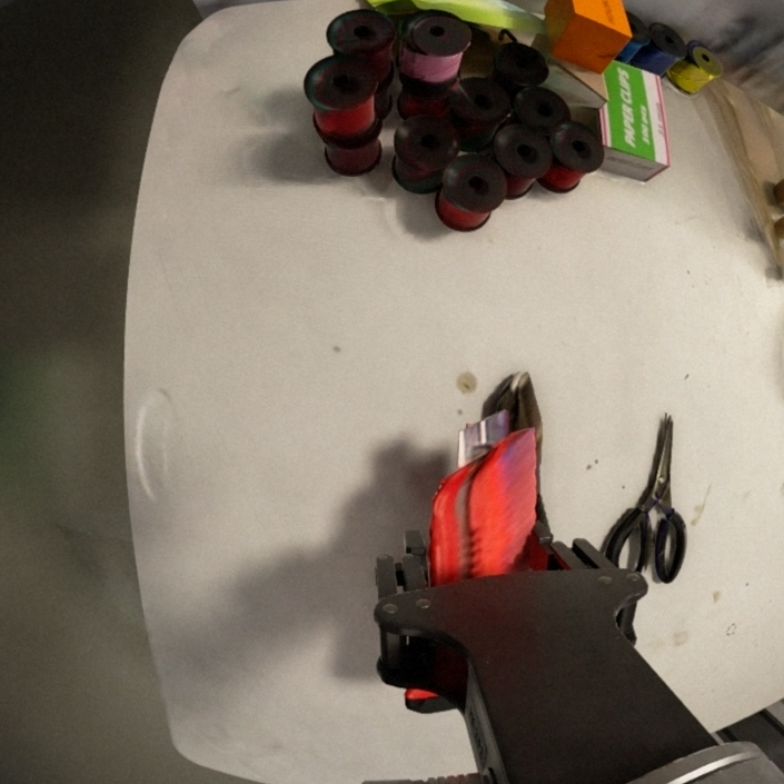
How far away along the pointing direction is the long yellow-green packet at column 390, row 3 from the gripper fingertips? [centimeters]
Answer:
1.3
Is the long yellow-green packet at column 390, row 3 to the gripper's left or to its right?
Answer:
left
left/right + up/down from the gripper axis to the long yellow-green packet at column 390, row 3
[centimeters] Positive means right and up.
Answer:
-3.8, 28.8
